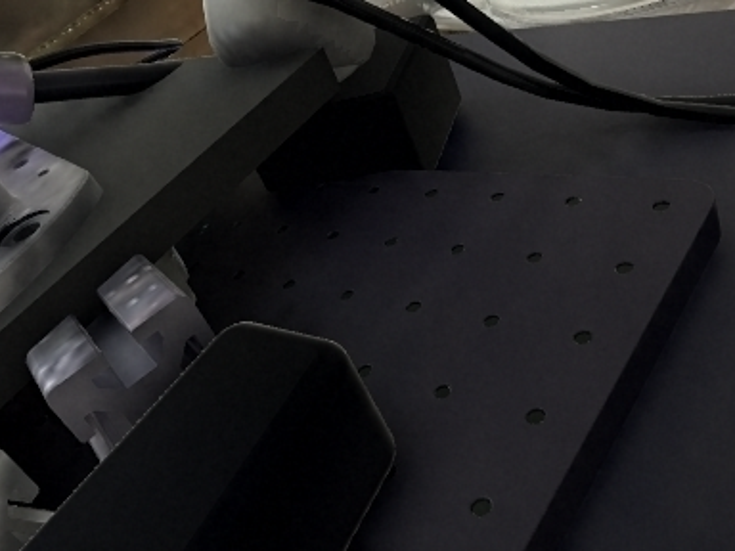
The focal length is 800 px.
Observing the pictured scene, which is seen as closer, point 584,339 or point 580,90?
point 584,339

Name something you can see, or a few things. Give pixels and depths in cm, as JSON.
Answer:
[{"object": "black cable", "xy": [35, 66], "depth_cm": 31.8}]

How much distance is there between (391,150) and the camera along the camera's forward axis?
0.287m

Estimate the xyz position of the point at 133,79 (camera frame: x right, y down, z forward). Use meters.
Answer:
(-0.088, -0.073, 0.296)

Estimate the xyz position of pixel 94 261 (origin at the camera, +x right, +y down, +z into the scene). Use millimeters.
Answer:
(-72, -4, 209)

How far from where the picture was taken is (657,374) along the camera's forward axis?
196 millimetres

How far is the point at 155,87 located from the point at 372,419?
180mm

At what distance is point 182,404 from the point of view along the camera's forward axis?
0.169 metres

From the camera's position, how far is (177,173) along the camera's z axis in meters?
0.226

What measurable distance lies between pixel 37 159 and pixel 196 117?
5.7 centimetres

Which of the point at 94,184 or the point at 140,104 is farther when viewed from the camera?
the point at 140,104

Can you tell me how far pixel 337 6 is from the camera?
25.0cm

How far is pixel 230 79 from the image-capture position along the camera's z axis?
0.271 m

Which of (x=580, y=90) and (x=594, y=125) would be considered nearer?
(x=580, y=90)

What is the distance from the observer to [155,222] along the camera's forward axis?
0.728ft

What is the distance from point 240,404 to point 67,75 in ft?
0.577

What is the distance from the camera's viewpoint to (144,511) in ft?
0.488

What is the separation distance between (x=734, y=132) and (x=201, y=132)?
16.5 centimetres
